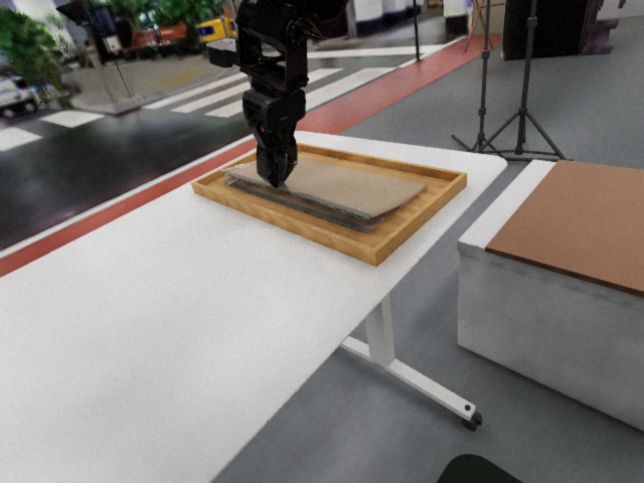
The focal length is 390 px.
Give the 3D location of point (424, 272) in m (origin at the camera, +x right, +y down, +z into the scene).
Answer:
(0.448, 0.135, 1.688)

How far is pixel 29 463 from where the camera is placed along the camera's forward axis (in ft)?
1.217

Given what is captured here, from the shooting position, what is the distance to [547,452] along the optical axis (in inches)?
39.98

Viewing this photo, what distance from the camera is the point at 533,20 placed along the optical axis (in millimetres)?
1863

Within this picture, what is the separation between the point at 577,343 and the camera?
1008 millimetres

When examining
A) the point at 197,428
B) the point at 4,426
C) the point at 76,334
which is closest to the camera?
the point at 197,428

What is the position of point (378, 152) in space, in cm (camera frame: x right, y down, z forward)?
(12.6, -19.7, 85.4)

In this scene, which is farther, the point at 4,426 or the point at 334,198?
the point at 334,198

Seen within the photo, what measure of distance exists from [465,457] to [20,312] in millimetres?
803

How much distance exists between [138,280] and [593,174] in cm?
132.8

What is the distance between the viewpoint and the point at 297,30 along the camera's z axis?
493 millimetres

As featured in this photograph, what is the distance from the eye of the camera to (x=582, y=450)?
1.005m

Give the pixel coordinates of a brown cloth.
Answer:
(363, 194)

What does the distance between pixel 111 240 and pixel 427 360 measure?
1.042m

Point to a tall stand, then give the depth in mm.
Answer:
(522, 115), 2118 mm

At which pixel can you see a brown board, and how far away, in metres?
(572,203), 1.110 metres

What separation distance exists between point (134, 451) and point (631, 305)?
3.291 feet

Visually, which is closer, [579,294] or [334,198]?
[334,198]

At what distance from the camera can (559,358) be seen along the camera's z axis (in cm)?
107.0

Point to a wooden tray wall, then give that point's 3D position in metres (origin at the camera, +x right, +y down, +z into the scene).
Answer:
[398,233], at (0.109, -0.011, 0.544)

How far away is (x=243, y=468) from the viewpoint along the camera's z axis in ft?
3.692
